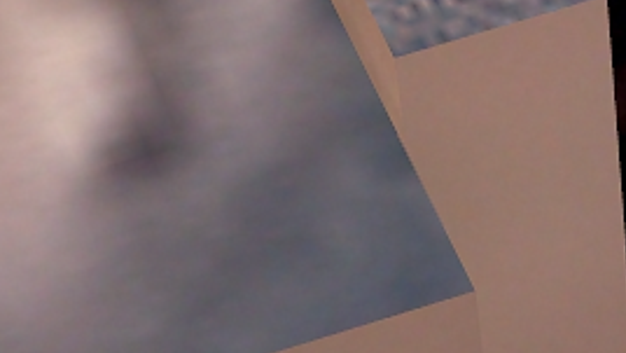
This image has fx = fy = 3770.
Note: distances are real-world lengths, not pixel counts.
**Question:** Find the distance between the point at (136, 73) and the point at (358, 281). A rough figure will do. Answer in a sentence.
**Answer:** The direct distance between the point at (136, 73) and the point at (358, 281) works out to 4 centimeters.

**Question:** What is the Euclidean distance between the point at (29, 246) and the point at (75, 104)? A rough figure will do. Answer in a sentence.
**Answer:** Measured point to point, the point at (29, 246) and the point at (75, 104) are 2 centimeters apart.

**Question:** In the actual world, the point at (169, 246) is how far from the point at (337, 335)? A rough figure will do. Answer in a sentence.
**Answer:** Measured in 3D, the distance from the point at (169, 246) to the point at (337, 335) is 2 centimeters.

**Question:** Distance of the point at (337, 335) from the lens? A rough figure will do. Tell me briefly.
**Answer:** The point at (337, 335) is at a depth of 35 centimeters.

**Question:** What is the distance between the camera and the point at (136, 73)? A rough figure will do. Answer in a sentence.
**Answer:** From the viewpoint of this photo, the point at (136, 73) is 38 centimeters away.

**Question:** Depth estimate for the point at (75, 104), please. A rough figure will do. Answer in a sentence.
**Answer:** Looking through the camera, the point at (75, 104) is about 38 centimeters away.

